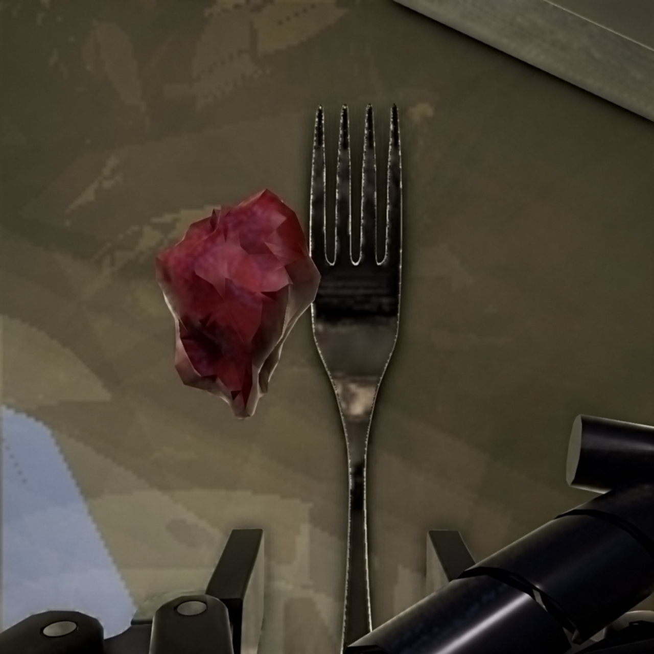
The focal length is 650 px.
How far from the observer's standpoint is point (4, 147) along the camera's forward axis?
15.7 cm

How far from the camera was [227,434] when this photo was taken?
16.1cm

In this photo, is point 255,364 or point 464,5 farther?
point 464,5

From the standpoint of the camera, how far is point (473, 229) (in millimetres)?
157

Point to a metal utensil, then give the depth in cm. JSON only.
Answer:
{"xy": [345, 306], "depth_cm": 15.6}

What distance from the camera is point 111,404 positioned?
0.161 m

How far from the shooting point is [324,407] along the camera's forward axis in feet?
0.527

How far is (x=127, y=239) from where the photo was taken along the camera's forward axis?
0.520 ft

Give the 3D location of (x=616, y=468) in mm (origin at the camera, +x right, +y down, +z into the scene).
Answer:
(35, 17, 79)

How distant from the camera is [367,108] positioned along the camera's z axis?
135mm

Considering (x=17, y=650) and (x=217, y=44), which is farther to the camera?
(x=217, y=44)

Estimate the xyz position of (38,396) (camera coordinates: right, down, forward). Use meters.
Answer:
(-0.071, 0.017, 0.161)

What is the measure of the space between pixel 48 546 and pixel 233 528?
0.047 m

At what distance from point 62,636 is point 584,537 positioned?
76 millimetres

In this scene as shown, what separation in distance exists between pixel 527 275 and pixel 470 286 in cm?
1.4

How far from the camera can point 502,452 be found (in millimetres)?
161

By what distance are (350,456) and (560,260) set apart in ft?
0.226

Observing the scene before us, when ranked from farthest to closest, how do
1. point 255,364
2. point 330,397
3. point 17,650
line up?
1. point 330,397
2. point 17,650
3. point 255,364
